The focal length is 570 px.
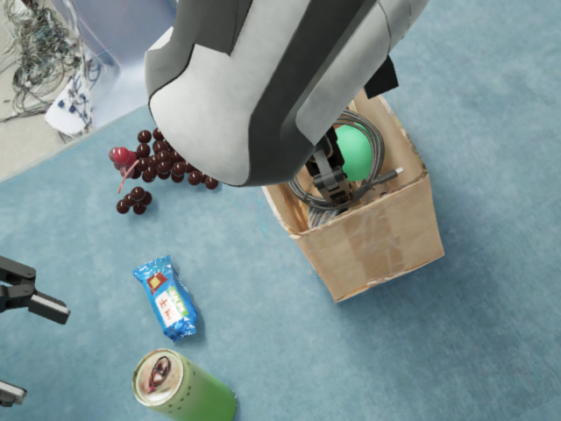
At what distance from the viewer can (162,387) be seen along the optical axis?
0.514 m

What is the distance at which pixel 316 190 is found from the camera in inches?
26.12

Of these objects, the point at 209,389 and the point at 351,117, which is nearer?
the point at 209,389

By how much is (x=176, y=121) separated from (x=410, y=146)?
0.295 meters

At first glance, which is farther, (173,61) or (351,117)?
(351,117)

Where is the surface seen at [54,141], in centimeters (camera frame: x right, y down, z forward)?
(-87.9, -26.8, 223.4)

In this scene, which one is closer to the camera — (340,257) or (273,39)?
(273,39)

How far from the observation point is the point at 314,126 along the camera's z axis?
0.936 feet

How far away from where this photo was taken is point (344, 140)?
0.628 meters

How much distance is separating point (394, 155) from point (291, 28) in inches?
17.44

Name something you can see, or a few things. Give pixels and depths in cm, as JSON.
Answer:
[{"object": "grey cable", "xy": [380, 148], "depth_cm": 61.0}, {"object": "blue cookie packet", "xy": [159, 290], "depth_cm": 68.1}, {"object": "green drink can", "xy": [168, 375], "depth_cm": 51.8}, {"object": "dark grapes", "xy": [172, 161], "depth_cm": 77.6}]

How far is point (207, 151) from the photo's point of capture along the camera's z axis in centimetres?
28.0

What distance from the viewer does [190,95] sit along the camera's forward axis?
0.256 meters

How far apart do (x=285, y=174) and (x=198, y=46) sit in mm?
86

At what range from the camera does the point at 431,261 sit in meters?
0.620

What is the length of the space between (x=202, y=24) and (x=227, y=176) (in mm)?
98

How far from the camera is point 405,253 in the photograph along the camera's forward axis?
0.585m

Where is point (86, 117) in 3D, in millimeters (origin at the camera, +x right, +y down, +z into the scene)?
(-722, -347, 2134)
